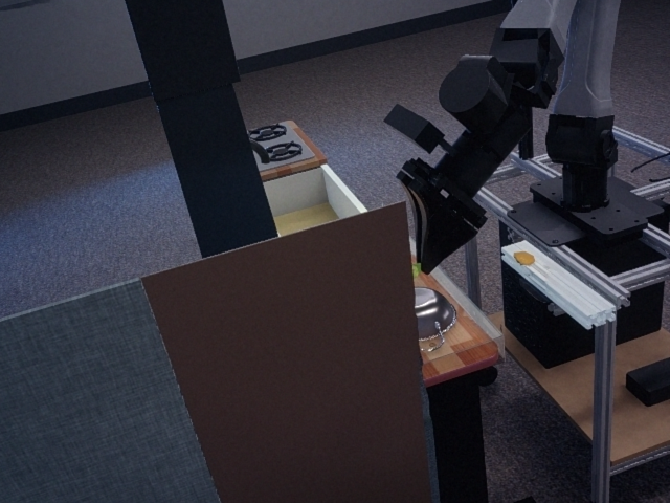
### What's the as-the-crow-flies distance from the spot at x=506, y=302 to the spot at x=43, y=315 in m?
Roughly 0.99 m.

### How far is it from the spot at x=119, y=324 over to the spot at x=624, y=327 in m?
Roughly 1.00 m.

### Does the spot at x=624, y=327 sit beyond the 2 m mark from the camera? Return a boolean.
False

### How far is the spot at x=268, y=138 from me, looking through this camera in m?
Roughly 1.52 m.

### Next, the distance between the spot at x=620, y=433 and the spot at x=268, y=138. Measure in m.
Roughly 0.92 m.

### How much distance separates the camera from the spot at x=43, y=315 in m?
Roughly 0.52 m.

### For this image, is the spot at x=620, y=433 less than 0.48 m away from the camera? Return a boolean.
False

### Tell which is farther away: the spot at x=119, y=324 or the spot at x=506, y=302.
The spot at x=506, y=302.

